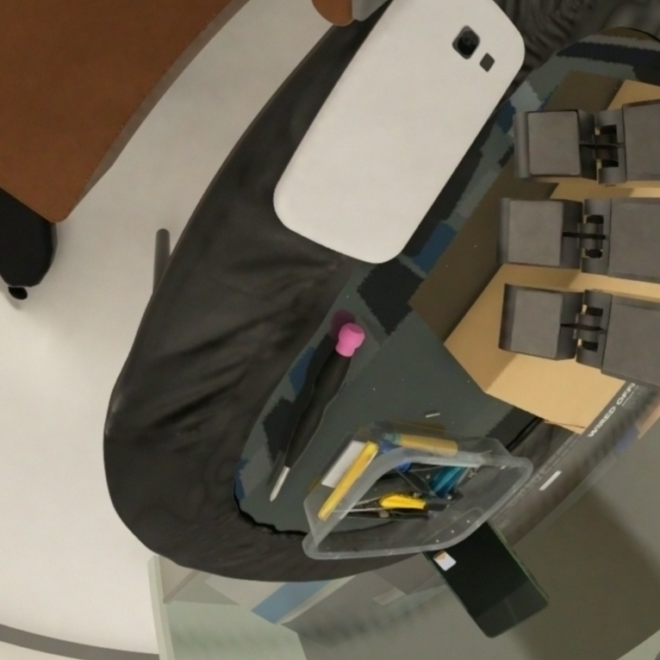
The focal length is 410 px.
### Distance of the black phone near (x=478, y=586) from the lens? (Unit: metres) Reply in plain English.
The estimated depth of the black phone near (x=478, y=586) from the camera is 0.354 meters.

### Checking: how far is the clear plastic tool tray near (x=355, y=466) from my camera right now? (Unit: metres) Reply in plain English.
The distance from the camera to the clear plastic tool tray near (x=355, y=466) comes out to 0.239 meters.

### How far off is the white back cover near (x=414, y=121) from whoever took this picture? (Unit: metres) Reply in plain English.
The distance from the camera to the white back cover near (x=414, y=121) comes out to 0.140 meters.

